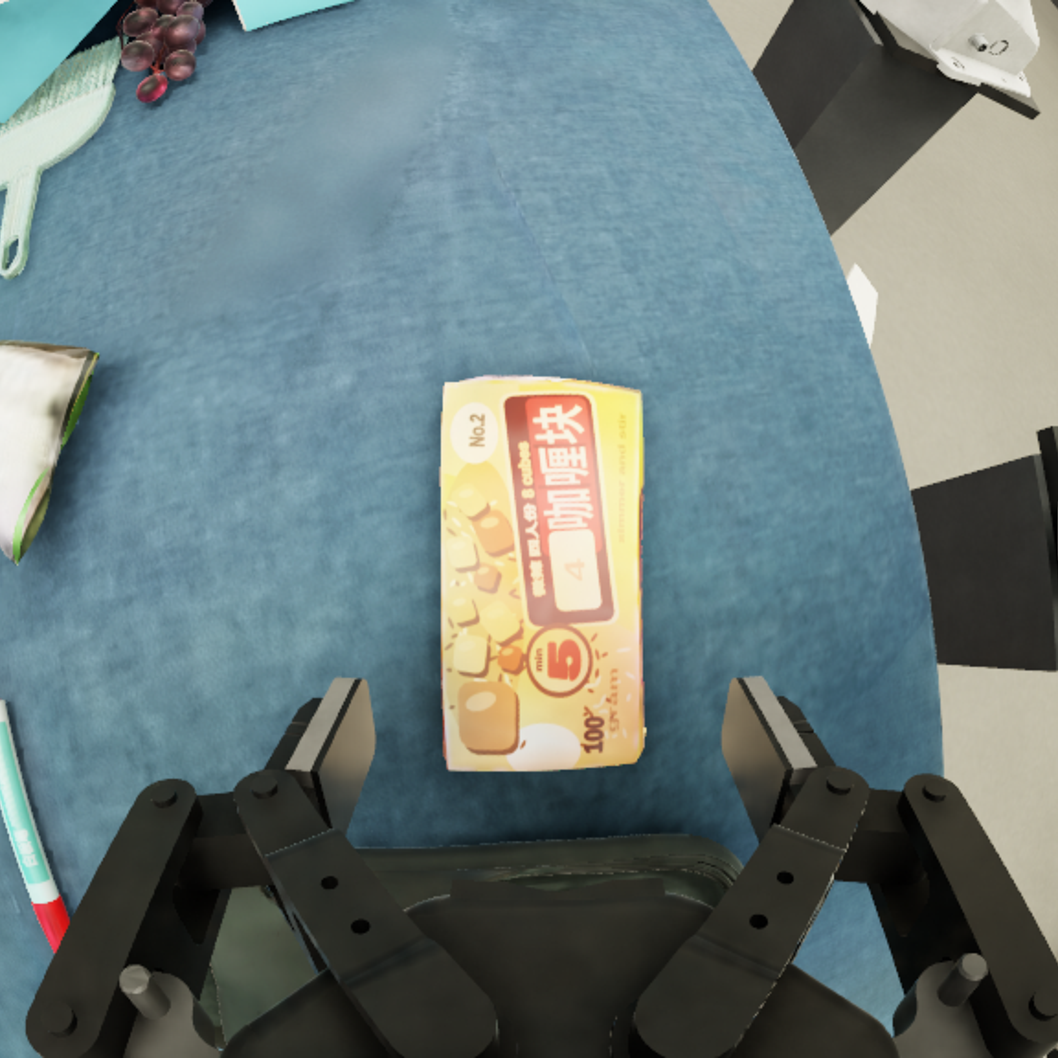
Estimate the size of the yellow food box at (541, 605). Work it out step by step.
Real size ≈ 15.4 cm
Endpoints: (539, 376), (544, 771)
Apparent size = √((544 - 539)² + (771 - 376)²) = 395 px
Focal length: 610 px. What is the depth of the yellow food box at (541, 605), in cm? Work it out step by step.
Distance from the camera = focal length × real size / apparent size = 610 × 15.4 / 395 = 23.8 cm
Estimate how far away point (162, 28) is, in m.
0.23
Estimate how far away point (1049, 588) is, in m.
0.29
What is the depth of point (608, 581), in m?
0.23
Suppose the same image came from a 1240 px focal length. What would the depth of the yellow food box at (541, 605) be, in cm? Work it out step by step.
Distance from the camera = focal length × real size / apparent size = 1240 × 15.4 / 395 = 48.3 cm
